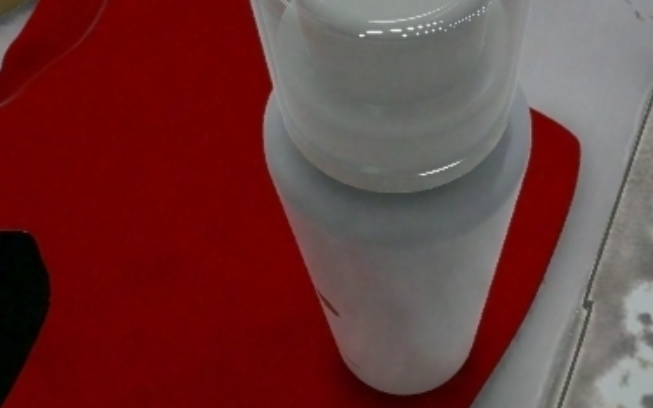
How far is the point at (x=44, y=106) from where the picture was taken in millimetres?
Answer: roughly 264 mm
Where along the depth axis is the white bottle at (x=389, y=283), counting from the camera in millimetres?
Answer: roughly 113 mm
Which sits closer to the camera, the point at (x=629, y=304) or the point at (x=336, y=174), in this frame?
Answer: the point at (x=336, y=174)
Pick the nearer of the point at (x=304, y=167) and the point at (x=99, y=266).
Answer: the point at (x=304, y=167)
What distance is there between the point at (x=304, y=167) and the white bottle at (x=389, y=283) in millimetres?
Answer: roughly 27 mm
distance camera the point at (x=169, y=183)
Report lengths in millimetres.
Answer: roughly 246 mm
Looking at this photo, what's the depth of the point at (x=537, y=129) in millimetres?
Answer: roughly 240 mm
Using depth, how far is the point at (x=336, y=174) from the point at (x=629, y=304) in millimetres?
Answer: roughly 159 mm
